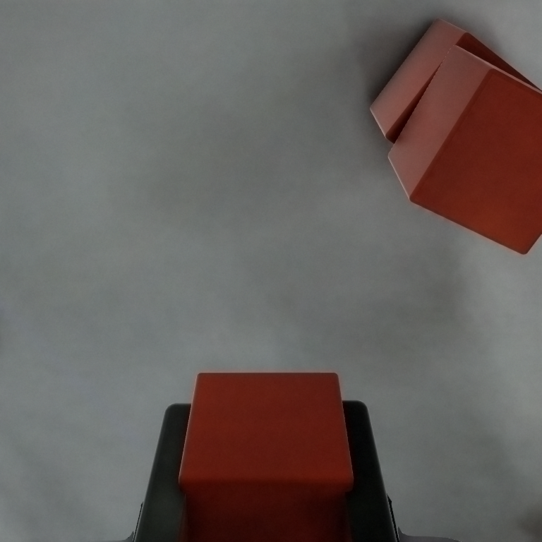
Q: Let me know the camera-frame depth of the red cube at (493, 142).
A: 105 mm
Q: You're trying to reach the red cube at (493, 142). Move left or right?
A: right
